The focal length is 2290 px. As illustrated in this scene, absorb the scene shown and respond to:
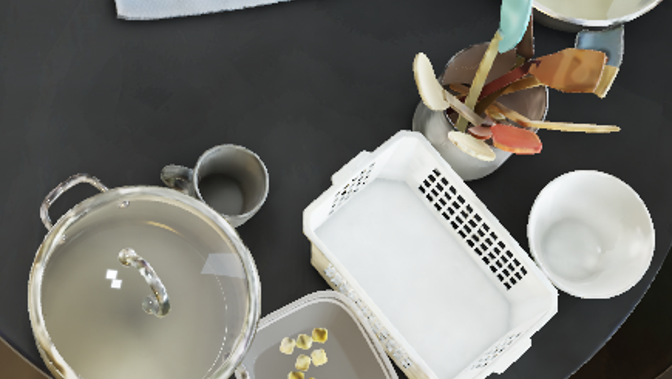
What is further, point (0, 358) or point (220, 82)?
point (0, 358)

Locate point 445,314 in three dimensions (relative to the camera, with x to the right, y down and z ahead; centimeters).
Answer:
(13.2, 15.1, 276.4)

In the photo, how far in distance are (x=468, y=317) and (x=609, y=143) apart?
0.299 meters

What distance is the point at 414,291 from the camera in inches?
108.80

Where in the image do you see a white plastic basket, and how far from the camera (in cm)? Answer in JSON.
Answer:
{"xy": [458, 293], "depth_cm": 277.4}

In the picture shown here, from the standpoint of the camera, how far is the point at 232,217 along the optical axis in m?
2.639

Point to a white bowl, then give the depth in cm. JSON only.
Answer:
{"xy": [583, 217], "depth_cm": 281.6}

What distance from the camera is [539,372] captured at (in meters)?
2.773

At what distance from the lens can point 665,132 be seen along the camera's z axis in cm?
289.0

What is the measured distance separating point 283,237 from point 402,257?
14.7 cm

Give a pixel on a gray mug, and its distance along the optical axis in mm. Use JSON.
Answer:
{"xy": [234, 195], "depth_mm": 2745}

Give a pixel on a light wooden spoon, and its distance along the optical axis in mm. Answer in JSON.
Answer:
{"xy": [430, 92], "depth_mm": 2618}

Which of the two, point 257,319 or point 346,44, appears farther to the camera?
point 346,44

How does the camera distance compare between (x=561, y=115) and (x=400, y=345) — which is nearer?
(x=400, y=345)

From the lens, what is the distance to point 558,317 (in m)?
2.796

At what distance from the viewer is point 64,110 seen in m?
2.737

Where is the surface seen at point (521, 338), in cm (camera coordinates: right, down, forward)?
(21.6, 17.3, 266.6)

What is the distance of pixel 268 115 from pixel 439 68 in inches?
8.98

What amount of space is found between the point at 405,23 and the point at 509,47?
22.0 centimetres

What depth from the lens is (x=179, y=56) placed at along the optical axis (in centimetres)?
278.5

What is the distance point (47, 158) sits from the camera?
2.718 m
